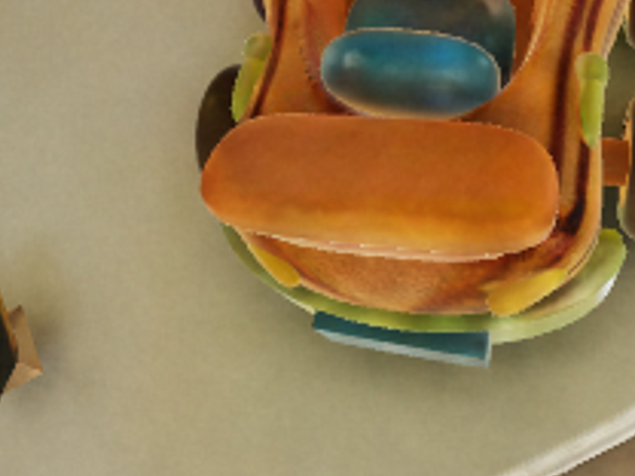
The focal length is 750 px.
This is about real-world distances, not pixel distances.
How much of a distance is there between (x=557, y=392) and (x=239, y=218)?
8.0 centimetres

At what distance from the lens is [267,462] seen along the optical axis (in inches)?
6.08

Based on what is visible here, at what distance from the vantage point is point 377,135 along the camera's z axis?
0.329 feet

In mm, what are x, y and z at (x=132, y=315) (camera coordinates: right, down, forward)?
(-43, 19, 172)

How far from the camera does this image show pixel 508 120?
10.7 centimetres

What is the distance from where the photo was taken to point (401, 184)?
0.096 meters

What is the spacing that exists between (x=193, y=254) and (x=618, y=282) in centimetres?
9.4

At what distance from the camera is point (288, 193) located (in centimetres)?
9.9

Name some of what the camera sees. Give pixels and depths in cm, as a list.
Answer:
- orange toy car [471, 178]: 9.4 cm

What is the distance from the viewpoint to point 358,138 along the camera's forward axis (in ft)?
0.330

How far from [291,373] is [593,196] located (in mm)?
78

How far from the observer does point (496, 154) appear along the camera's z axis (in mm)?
94

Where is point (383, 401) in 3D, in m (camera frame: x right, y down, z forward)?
(0.013, 0.034, 0.152)

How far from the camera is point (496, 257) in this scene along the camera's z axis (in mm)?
105
